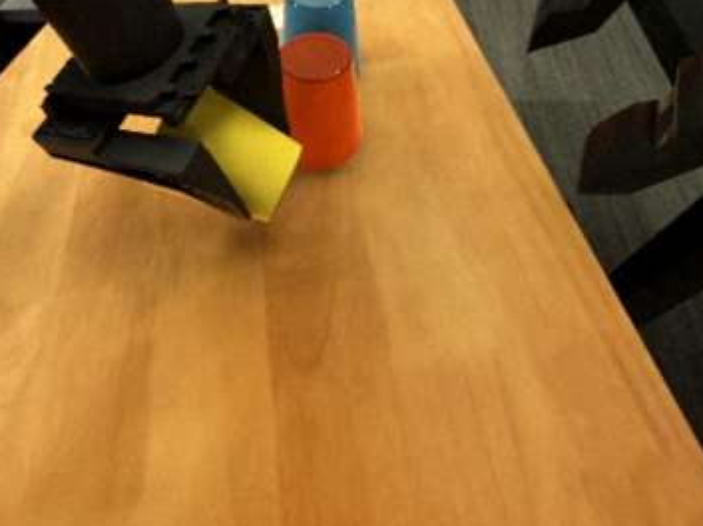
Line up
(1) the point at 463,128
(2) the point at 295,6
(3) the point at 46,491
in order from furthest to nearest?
(1) the point at 463,128
(2) the point at 295,6
(3) the point at 46,491

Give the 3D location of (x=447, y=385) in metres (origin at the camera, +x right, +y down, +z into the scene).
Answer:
(0.050, 0.067, 0.304)

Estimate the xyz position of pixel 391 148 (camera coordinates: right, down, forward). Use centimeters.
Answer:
(2.9, -9.6, 38.0)

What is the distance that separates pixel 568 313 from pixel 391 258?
0.108 metres

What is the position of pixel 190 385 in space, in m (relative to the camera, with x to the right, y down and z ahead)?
(-0.104, 0.075, 0.289)

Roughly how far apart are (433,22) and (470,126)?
139 mm

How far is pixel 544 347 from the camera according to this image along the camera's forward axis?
0.319m

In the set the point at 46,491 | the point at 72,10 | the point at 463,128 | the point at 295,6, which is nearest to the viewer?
the point at 72,10

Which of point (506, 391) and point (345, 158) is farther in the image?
point (345, 158)

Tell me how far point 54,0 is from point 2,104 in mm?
331

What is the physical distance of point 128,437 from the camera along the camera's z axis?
0.273m

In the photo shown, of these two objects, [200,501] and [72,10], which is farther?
[200,501]

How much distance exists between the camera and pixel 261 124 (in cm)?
26.9

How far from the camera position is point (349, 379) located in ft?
0.985

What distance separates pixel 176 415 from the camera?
0.923 ft

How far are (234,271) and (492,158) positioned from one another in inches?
8.57

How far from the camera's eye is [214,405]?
0.938ft

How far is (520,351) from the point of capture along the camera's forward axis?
1.039ft

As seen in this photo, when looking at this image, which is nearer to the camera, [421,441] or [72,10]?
[72,10]

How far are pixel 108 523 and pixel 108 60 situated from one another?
9.69 inches

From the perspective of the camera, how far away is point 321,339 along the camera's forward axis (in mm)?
309

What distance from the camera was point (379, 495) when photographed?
277 mm

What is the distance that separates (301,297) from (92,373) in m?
0.146
